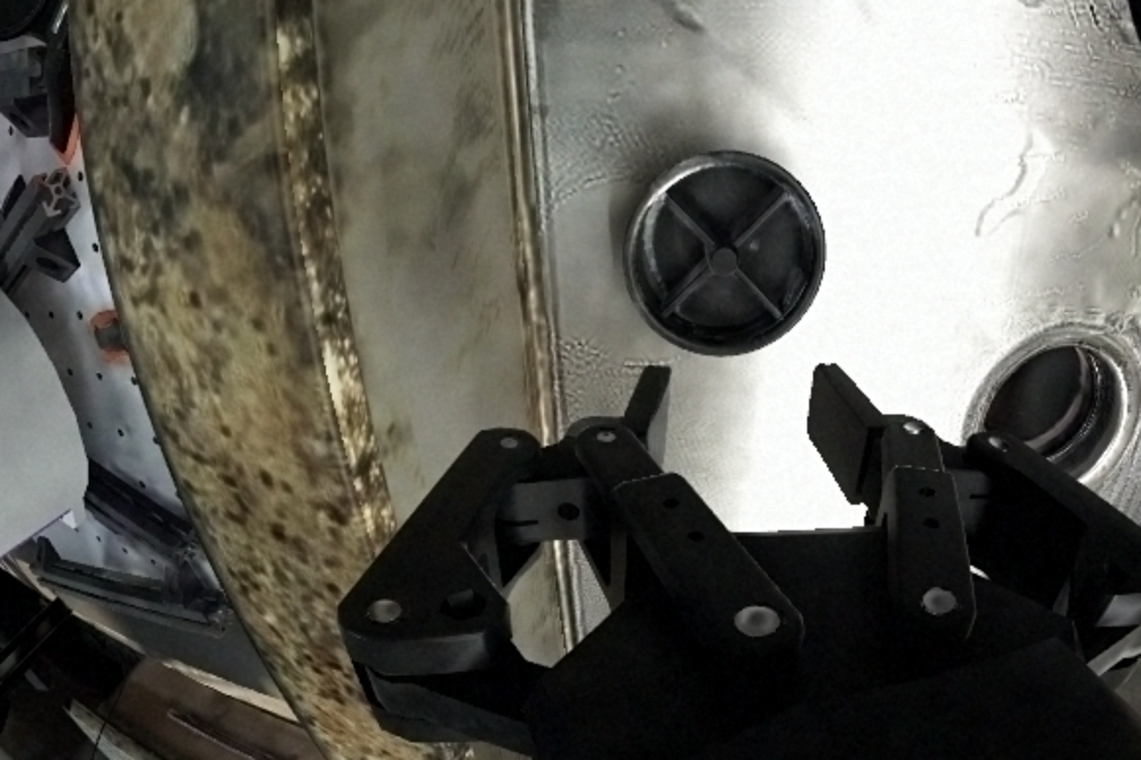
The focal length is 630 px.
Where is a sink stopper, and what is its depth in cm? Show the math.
Position in the image: (725, 271)
Edges: (650, 327), (797, 180)
Size in pixels = √((797 - 650)² + (327 - 180)²) = 208 px
Real size ≈ 8.4 cm
Depth = focal length × real size / size in pixels = 630 × 8.4 / 208 = 25.4 cm
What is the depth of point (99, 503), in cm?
31.7
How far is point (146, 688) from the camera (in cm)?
58.3
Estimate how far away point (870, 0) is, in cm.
21.6
